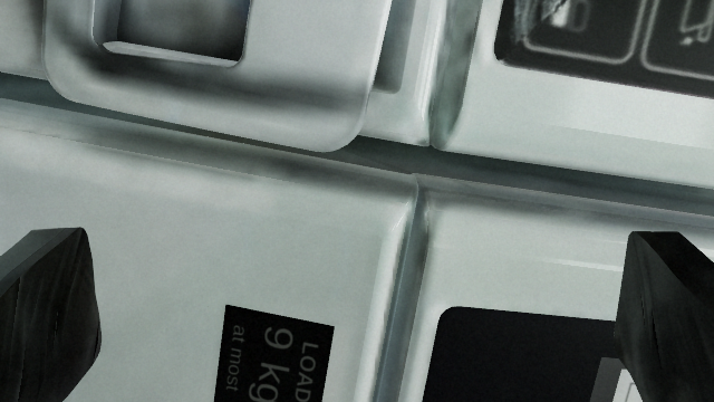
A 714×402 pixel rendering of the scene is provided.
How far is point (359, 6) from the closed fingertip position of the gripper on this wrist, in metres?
0.09

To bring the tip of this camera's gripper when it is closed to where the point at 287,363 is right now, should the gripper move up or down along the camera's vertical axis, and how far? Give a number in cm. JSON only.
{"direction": "down", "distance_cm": 4.4}

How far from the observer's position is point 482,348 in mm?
231

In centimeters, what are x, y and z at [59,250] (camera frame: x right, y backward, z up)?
(-4.1, -10.2, -0.7)

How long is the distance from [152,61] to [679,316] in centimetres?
16.1

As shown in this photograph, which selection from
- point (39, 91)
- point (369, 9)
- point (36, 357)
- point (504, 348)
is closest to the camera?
point (36, 357)

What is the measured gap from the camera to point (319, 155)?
25.0 cm

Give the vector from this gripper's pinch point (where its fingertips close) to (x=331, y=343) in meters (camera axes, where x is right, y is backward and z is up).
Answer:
(-0.008, -0.104, -0.037)

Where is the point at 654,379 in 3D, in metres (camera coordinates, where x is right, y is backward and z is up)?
(0.041, -0.101, -0.025)

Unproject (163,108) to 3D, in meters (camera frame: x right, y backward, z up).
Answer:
(-0.056, -0.212, 0.027)

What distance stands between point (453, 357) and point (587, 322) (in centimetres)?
4.5

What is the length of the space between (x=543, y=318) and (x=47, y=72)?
168 millimetres

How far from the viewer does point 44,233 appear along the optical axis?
0.10 meters

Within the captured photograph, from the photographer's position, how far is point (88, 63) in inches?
8.25

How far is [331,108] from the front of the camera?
0.687 feet

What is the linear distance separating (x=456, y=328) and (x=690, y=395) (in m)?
0.14

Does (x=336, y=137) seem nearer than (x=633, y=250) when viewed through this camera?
No

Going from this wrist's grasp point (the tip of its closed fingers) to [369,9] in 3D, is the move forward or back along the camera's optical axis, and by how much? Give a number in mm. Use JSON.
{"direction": "forward", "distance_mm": 72}

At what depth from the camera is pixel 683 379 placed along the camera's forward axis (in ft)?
0.31

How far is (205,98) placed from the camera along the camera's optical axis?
0.689 feet

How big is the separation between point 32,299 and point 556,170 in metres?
0.24

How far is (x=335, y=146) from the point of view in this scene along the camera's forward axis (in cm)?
21.4

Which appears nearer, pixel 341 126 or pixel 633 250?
pixel 633 250

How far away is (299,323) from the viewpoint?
230mm

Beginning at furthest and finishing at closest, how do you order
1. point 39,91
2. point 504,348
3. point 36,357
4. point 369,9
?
point 39,91
point 504,348
point 369,9
point 36,357

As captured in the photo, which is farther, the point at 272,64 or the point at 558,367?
the point at 558,367

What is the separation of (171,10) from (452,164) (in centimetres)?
11.9
